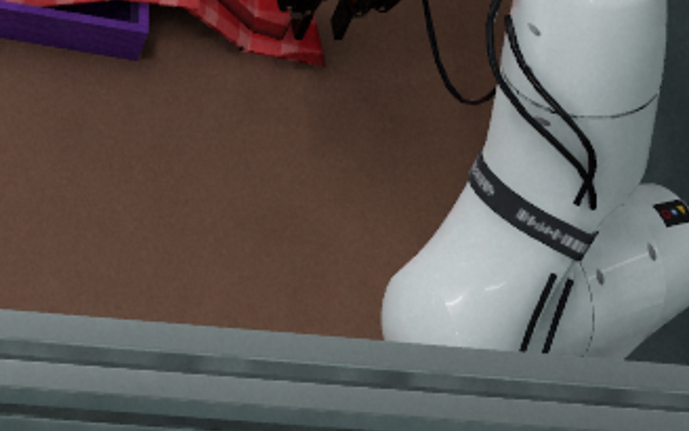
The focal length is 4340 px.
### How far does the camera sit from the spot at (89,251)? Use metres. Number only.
3.43

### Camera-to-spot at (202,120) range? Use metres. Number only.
3.53

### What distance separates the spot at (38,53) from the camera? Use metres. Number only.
3.52

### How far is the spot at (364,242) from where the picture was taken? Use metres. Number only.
3.50

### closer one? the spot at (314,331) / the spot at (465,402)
spot at (465,402)

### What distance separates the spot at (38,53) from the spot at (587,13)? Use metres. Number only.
0.78

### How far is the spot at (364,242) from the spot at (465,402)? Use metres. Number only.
1.60

